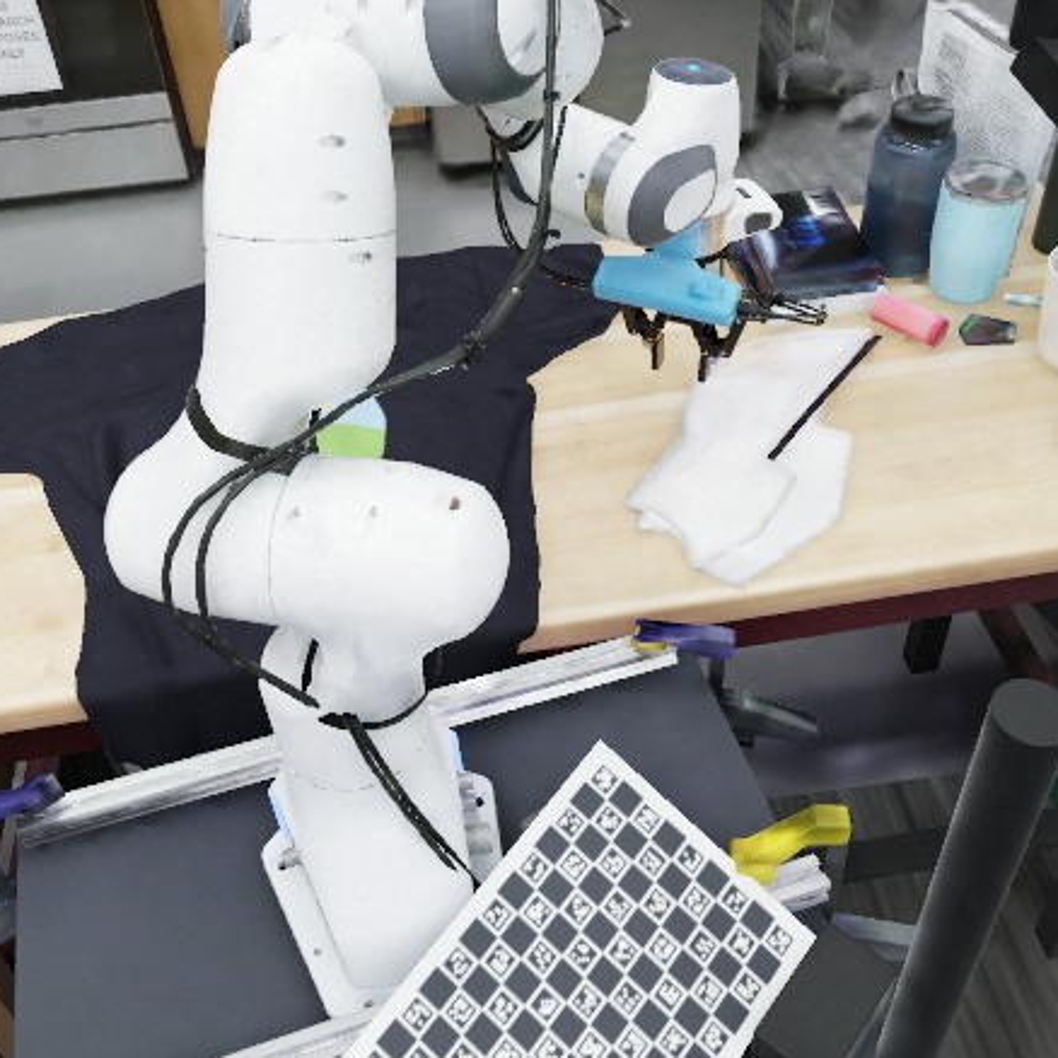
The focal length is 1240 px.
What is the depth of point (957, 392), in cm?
134.8
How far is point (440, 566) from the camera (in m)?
0.702
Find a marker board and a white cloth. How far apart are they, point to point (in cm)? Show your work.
Marker board: at (614, 1022), depth: about 82.1 cm
White cloth: at (742, 431), depth: about 131.5 cm
Difference across the image: about 42.3 cm
Depth difference = 131.5 - 82.1 = 49.4 cm
Straight-line distance = sqrt(difference across the image^2 + depth difference^2) = sqrt(42.3^2 + 49.4^2) = 65.0 cm
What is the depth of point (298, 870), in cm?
95.6
